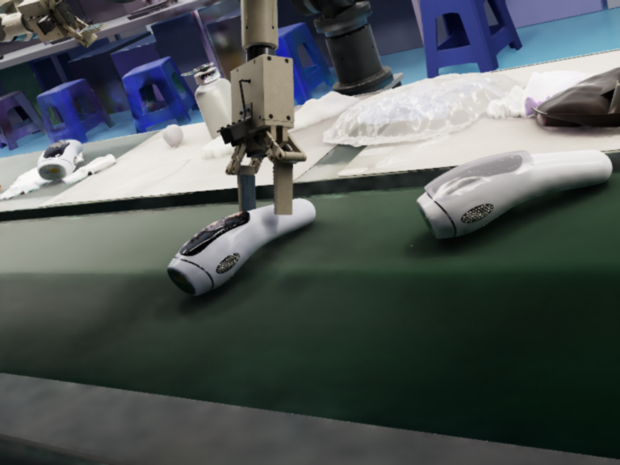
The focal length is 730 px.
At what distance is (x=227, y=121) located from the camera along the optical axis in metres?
1.329

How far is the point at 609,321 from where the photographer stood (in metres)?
0.537

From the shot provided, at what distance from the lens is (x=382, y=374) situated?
571mm

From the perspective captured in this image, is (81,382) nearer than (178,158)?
Yes

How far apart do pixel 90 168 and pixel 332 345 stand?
0.933m

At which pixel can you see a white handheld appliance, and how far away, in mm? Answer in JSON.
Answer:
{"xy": [214, 266], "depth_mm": 781}

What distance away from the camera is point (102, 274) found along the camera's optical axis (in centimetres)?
97.4

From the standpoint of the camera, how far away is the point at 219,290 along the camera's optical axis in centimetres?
80.8

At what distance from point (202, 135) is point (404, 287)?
0.824 meters

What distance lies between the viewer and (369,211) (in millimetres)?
867

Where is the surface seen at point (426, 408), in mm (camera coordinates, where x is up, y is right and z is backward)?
(-125, 83, -518)

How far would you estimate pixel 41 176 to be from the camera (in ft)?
4.766

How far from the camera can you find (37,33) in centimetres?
145.6

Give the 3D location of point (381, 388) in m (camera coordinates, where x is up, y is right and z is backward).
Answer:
(-0.119, 0.054, -0.555)

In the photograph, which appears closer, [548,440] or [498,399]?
[548,440]

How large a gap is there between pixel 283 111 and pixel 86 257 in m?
0.407

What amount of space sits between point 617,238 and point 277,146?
0.362 meters

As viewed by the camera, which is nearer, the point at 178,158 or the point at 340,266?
the point at 340,266
